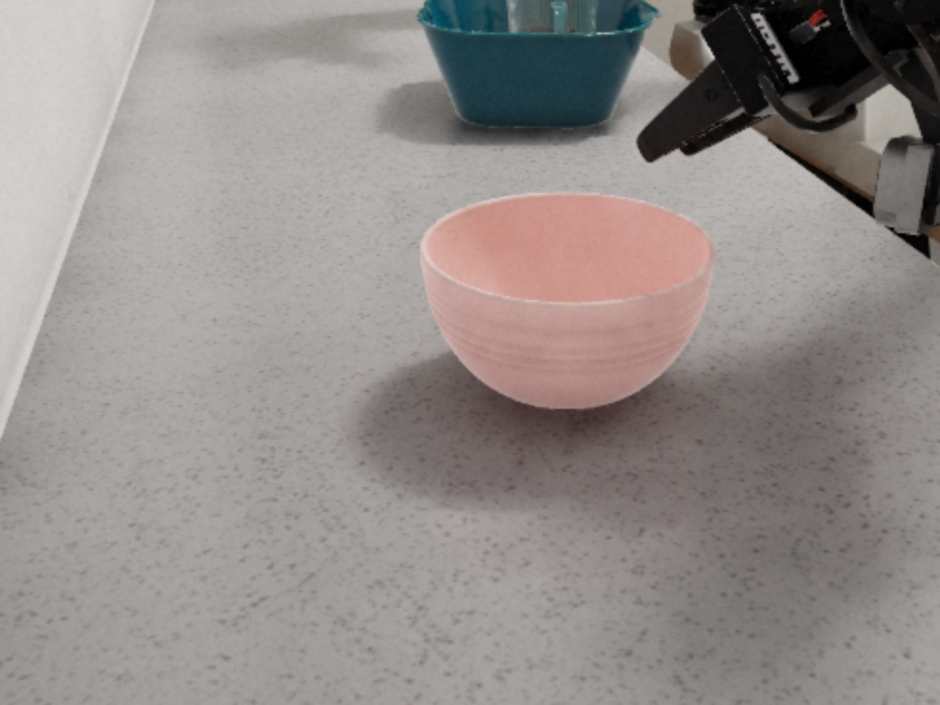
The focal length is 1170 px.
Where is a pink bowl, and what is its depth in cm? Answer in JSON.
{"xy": [520, 277], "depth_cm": 64.8}
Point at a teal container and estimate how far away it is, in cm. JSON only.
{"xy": [585, 81], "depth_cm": 99.8}
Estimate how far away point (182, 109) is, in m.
1.069
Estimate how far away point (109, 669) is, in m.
0.416
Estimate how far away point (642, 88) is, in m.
1.162
